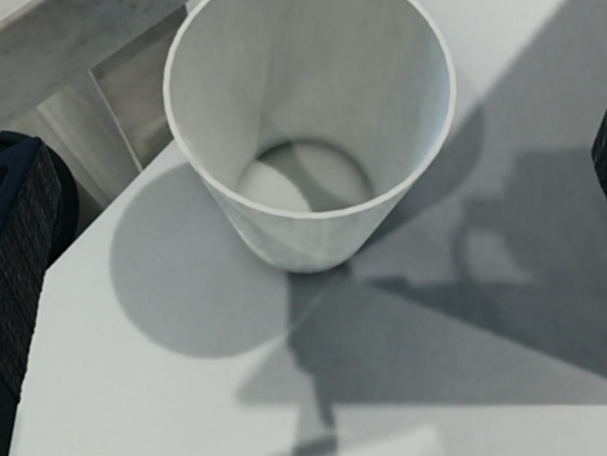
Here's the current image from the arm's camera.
viewer distance to the white cup at (291, 73) (millimeters) = 232
camera proximity pixel (103, 63) vs pixel (474, 216) = pixel (103, 63)
Euclidean the white cup at (291, 73)–pixel (321, 116) (millimeters) = 27
straight-line distance pixel (474, 216) to pixel (349, 102) (millimeters) = 69
distance between pixel (103, 63) and pixel (368, 81) (millimeters) = 87
